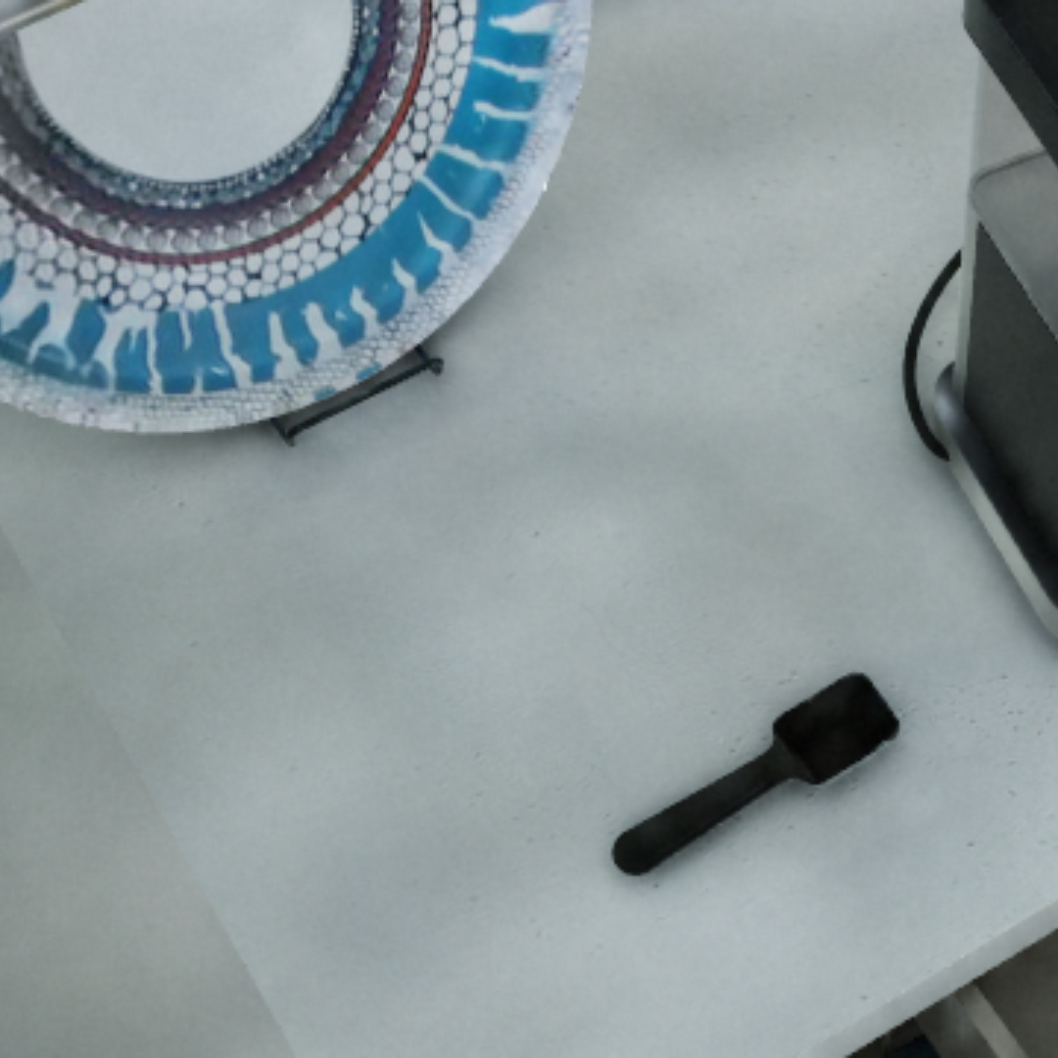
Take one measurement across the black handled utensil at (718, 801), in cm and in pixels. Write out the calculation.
Actual size ≈ 15.1 cm
Endpoints: (617, 864), (884, 700)
Size in the image = √((884 - 617)² + (864 - 700)²) = 313 px
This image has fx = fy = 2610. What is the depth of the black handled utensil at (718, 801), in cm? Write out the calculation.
Distance from the camera = focal length × actual size / size in the image = 2610 × 15.1 / 313 = 125.9 cm
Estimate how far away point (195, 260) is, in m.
1.351
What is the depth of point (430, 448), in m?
1.384
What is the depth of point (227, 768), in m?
1.284
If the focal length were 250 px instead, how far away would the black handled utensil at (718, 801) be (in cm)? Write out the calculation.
Distance from the camera = focal length × actual size / size in the image = 250 × 15.1 / 313 = 12.1 cm
